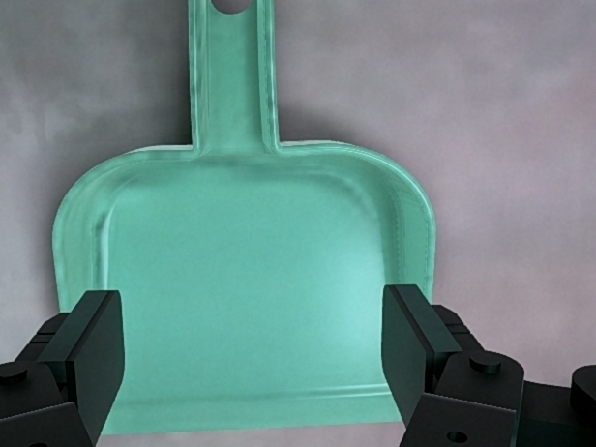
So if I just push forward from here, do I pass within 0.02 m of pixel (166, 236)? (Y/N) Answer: N
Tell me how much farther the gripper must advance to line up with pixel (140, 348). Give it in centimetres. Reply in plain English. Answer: In the gripper's forward direction, the gap from the tips to pixel (140, 348) measures 11.3 cm.
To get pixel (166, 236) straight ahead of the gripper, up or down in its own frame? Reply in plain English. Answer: For pointing at pixel (166, 236), the required vertical shift in the gripper's own frame is down.
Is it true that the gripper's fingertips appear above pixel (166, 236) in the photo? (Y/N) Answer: N.
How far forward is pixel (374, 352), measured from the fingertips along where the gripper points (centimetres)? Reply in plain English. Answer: The fingertips would draw even with pixel (374, 352) after a forward move of 11.3 cm.
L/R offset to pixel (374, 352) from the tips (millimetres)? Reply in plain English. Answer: The lateral move that lines the hand up with pixel (374, 352) is 50 mm right.
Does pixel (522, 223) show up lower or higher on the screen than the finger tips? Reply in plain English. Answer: Pixel (522, 223) is higher in the image.
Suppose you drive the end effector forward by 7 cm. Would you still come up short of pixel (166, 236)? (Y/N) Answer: Y
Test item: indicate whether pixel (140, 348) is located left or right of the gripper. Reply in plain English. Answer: With respect to the fingers, pixel (140, 348) is located on the left.
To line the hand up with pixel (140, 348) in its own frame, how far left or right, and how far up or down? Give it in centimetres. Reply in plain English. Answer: Aligning the claw with pixel (140, 348) in the tool frame takes 4.7 cm left and 5.8 cm down.
